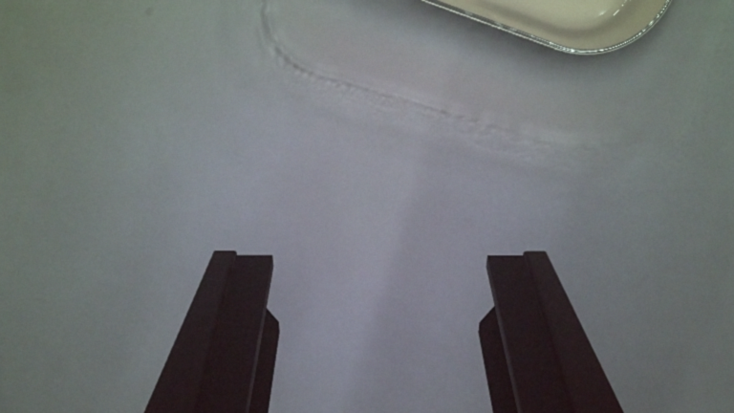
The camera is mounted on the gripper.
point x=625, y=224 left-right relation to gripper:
Right
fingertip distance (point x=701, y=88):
0.18 m
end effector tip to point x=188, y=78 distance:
0.15 m
